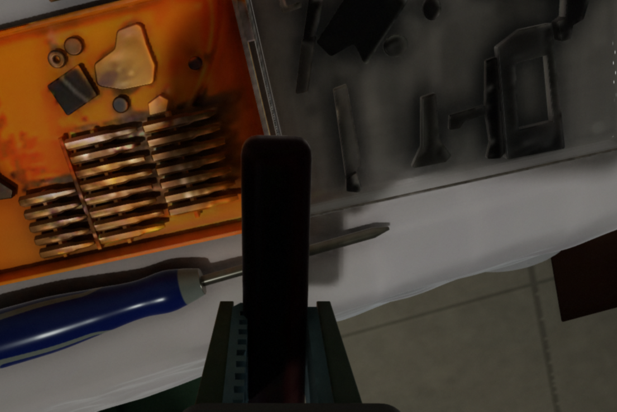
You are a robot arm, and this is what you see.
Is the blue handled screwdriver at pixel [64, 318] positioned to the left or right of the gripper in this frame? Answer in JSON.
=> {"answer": "left"}
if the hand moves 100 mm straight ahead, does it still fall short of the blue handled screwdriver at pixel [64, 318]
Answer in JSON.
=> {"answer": false}
